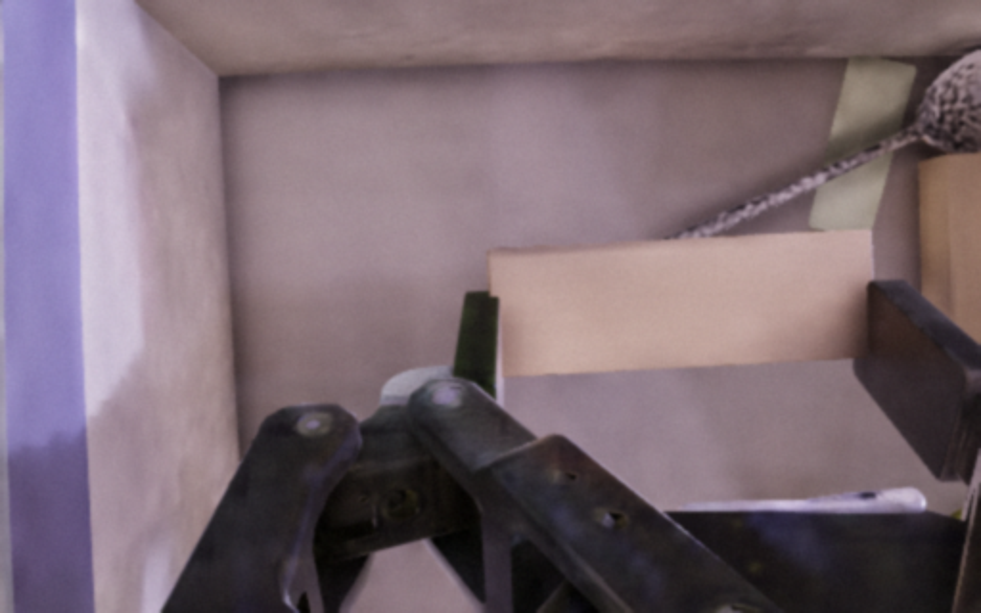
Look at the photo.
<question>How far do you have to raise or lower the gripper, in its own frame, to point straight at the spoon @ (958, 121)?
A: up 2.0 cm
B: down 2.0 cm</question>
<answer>A</answer>
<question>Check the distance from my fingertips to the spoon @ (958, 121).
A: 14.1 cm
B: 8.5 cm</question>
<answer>A</answer>
